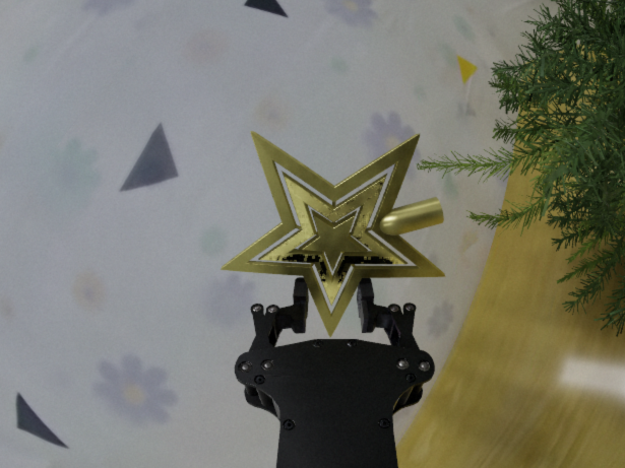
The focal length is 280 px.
**Distance from camera: which is greater, pixel (x=516, y=246) or the gold star ornament at (x=395, y=218)?
(A) pixel (x=516, y=246) (B) the gold star ornament at (x=395, y=218)**
A

**Distance from camera: which is greater, pixel (x=398, y=445) or pixel (x=250, y=357)?
(A) pixel (x=398, y=445) (B) pixel (x=250, y=357)**
A

**Distance from camera: which is greater, pixel (x=510, y=270) or pixel (x=320, y=431)?
(A) pixel (x=510, y=270) (B) pixel (x=320, y=431)**
A

